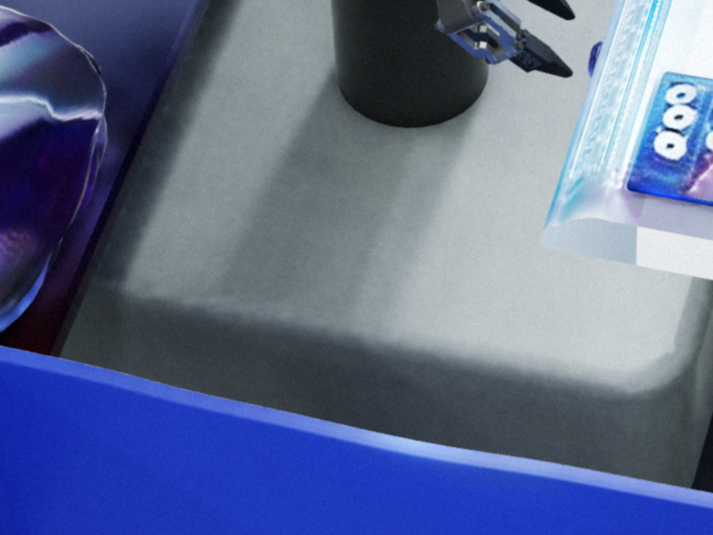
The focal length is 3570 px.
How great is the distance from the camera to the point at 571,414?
2850 mm

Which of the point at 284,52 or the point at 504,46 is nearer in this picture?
the point at 504,46

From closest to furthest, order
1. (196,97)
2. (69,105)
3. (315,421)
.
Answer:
(315,421) → (69,105) → (196,97)

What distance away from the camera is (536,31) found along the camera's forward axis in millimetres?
3049

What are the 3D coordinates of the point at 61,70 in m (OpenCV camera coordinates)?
(-0.229, -0.153, 2.777)

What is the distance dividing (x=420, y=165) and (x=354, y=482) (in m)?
0.624

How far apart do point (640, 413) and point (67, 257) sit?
1.558 ft

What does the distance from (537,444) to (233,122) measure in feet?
1.244

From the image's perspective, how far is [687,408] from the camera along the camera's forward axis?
9.411ft

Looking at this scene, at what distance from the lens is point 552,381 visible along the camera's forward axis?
2827mm

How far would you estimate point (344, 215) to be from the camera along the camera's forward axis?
2929 millimetres

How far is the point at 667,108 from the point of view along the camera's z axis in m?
2.365

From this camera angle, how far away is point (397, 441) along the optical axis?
234.6 centimetres

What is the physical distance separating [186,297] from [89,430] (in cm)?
46.4

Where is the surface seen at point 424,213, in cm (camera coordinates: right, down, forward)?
(5.6, -4.4, 292.7)

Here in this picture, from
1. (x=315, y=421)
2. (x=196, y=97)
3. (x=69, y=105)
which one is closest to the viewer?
(x=315, y=421)

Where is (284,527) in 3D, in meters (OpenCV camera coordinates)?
(-0.049, 0.178, 2.449)

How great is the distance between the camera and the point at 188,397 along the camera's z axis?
2375 millimetres

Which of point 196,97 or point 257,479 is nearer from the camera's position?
point 257,479

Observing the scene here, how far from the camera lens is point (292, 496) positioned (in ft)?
7.929

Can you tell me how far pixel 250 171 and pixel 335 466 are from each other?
0.631m

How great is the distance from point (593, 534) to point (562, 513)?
0.089ft

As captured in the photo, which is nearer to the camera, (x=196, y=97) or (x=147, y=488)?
(x=147, y=488)
